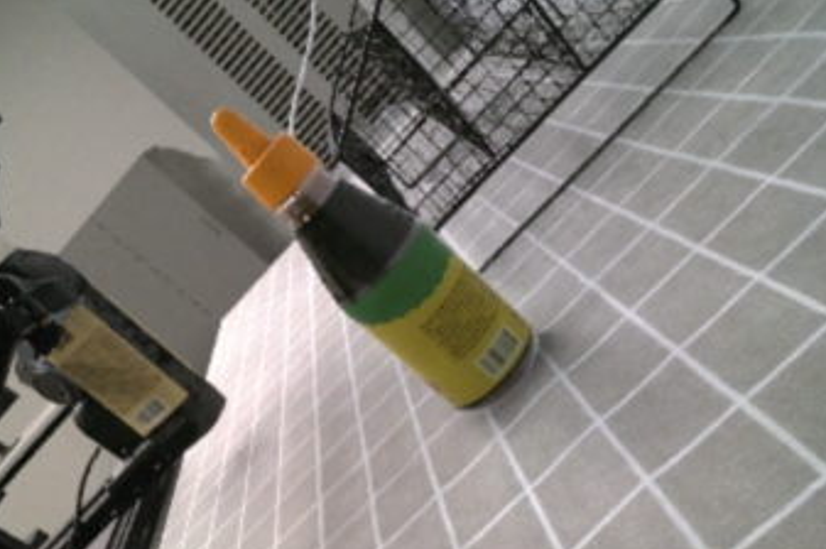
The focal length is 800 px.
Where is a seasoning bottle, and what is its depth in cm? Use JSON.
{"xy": [459, 329], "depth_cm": 36.0}
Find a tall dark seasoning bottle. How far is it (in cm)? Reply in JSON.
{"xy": [131, 366], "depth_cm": 62.1}
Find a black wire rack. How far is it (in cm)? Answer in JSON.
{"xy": [341, 143], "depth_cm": 47.7}
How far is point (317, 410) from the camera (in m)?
0.592
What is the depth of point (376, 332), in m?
0.368
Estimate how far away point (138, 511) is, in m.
0.932
